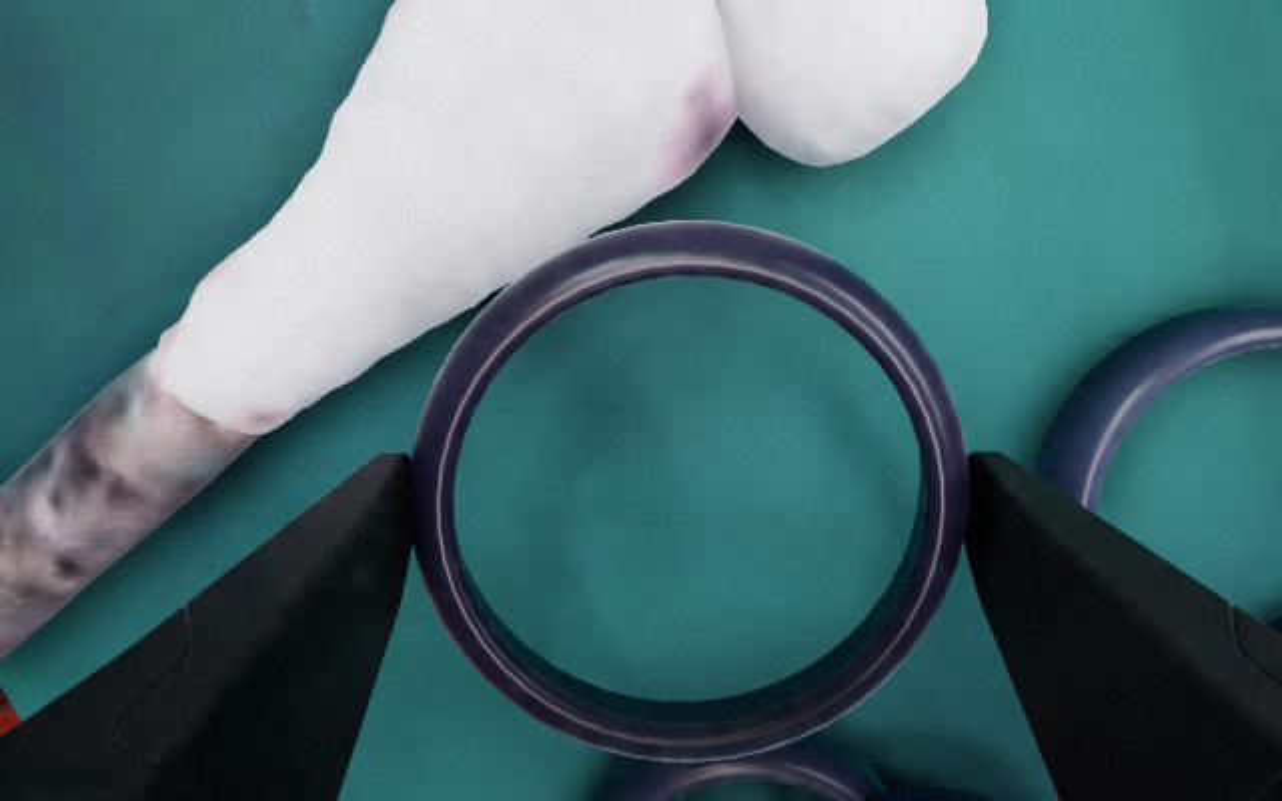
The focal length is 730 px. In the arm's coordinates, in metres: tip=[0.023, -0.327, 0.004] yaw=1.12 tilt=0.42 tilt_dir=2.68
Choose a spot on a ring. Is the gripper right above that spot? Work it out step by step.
Ring: pixel (1138, 363)
Spot straight below the gripper: (665, 410)
Offset right in the image ≈ 0.093 m
Offset up in the image ≈ 0.012 m
Image right, in the arm's axes = (cos(yaw), sin(yaw)) = (cos(1.12), sin(1.12)) = (0.436, 0.900)
Image up, in the arm's axes = (-sin(yaw), cos(yaw)) = (-0.900, 0.436)
Move = offset right × image right + offset up × image up = 0.093 × (0.436, 0.900) + 0.012 × (-0.900, 0.436) = (0.030, 0.089) m
New position = tip + move = (0.023, -0.327) + (0.030, 0.089) = (0.053, -0.238) m
Distance to move = √(0.030² + 0.089²) = 0.094 m
Lined up (within 0.02 m)? 0.094 ≥ 0.02, so no
